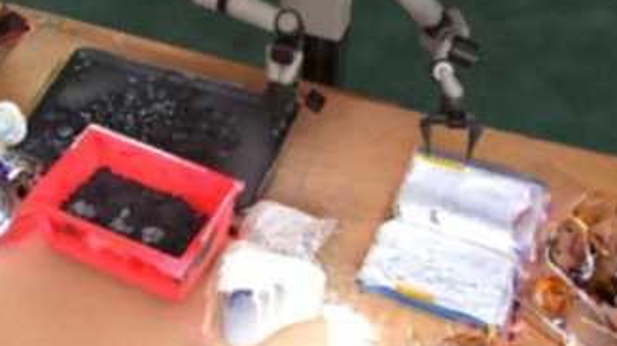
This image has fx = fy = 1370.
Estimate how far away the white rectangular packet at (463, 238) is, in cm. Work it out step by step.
Actual size ≈ 32.0 cm
Opposite edges: (392, 215), (525, 259)
Apparent size = √((525 - 392)² + (259 - 215)²) = 140 px
Depth = focal length × actual size / apparent size = 1370 × 32.0 / 140 = 313.1 cm
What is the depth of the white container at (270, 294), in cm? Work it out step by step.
Actual size ≈ 23.1 cm
Opposite edges: (216, 294), (323, 294)
Apparent size = 323 - 216 = 107 px
Depth = focal length × actual size / apparent size = 1370 × 23.1 / 107 = 295.8 cm
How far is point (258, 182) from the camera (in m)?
3.194
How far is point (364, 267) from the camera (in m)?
3.030
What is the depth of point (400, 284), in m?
3.002
